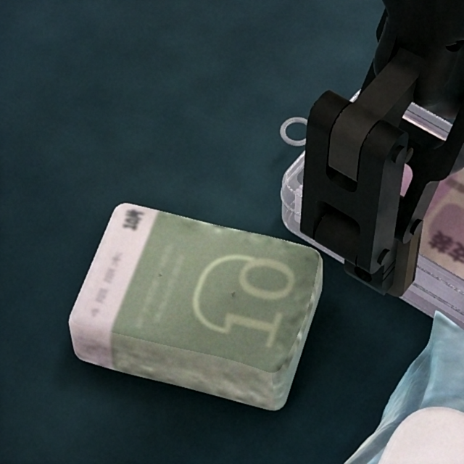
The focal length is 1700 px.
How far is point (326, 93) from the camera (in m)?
0.444
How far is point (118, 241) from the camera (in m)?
0.555
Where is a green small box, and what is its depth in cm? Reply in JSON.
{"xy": [228, 344], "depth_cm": 53.2}
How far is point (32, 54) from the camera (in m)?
0.631
